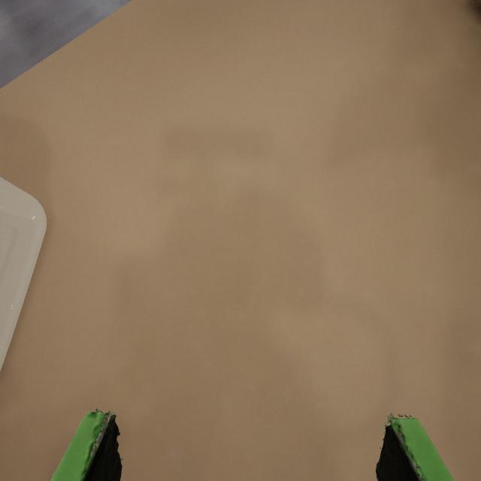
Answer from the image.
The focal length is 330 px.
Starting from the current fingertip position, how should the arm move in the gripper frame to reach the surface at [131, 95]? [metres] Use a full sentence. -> The three-part move needed to put the fingertips on the surface at [131, 95] is 0.100 m left, 0.109 m up and 0.241 m forward.
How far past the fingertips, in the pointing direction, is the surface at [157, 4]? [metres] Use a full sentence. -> The forward distance from the fingertips along the tool axis to the surface at [157, 4] is 0.287 m.
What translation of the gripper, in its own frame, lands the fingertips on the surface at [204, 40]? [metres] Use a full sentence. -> In the tool frame, the surface at [204, 40] is offset from the fingertips by 0.035 m left, 0.155 m up and 0.260 m forward.
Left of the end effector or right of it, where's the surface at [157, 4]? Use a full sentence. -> Aligning the TCP with the surface at [157, 4] requires a shift to the left.
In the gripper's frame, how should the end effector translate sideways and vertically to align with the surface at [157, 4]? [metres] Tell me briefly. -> Shift 0.081 m left and 0.190 m up.
